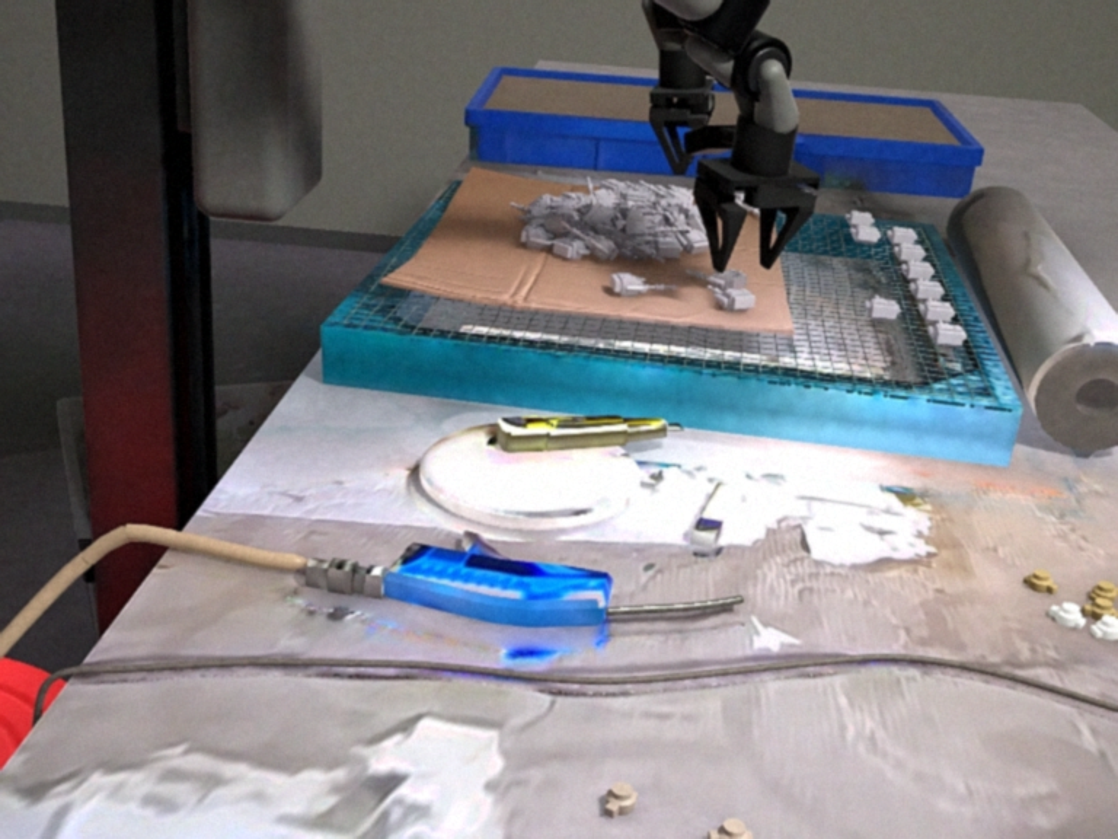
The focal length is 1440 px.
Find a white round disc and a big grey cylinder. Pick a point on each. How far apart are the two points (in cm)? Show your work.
White round disc: pixel (479, 488), depth ≈ 110.8 cm
Big grey cylinder: pixel (1075, 377), depth ≈ 124.8 cm
Gap across the image ≈ 51.8 cm
Depth gap = 124.8 - 110.8 = 14.0 cm
Total distance = √(gap across the image² + depth gap²) = √(51.8² + 14.0²) = 53.7 cm
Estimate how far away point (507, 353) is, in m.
1.279
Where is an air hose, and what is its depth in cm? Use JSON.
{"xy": [178, 541], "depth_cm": 101.2}
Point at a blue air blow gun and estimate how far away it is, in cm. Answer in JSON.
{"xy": [534, 586], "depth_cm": 96.2}
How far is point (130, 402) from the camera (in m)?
1.502
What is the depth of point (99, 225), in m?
1.430
